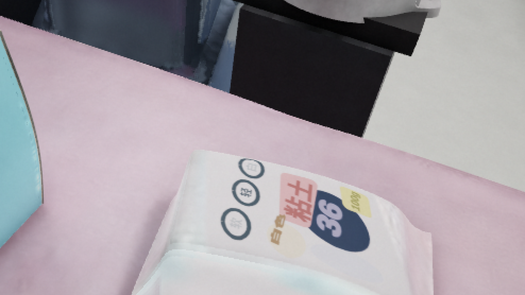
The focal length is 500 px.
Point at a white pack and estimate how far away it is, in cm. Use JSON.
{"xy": [265, 257], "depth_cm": 20.3}
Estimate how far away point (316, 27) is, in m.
0.444
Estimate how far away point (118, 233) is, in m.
0.258
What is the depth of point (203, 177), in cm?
23.3
